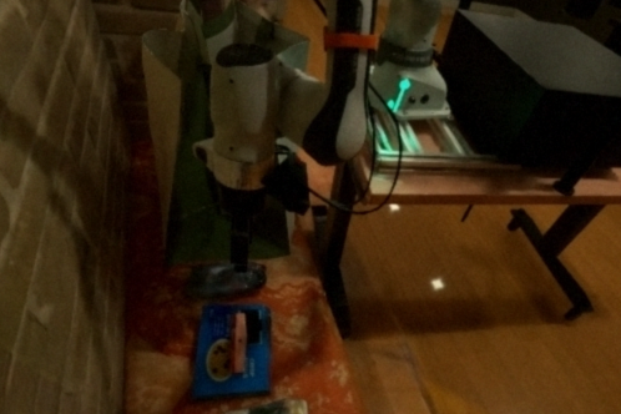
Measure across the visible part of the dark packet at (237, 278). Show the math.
Real size ≈ 17.1 cm
Edge pixels: (188, 283), (266, 276)
Size in pixels = √((266 - 188)² + (283 - 276)²) = 78 px
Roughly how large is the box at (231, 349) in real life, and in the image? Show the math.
Real size ≈ 19.7 cm
Edge pixels: (231, 304), (231, 399)
Size in pixels = 399 - 304 = 95 px
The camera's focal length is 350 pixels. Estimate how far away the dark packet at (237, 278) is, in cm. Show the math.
Depth = focal length · real size / size in pixels = 350 · 17.1 / 78 = 76.7 cm
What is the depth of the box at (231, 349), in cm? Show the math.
Depth = focal length · real size / size in pixels = 350 · 19.7 / 95 = 72.6 cm
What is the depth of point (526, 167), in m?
0.895
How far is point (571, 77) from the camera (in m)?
0.748
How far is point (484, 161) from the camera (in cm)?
80.6
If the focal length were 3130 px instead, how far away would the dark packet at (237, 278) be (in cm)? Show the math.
Depth = focal length · real size / size in pixels = 3130 · 17.1 / 78 = 686.2 cm
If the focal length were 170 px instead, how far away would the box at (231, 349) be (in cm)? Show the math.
Depth = focal length · real size / size in pixels = 170 · 19.7 / 95 = 35.3 cm
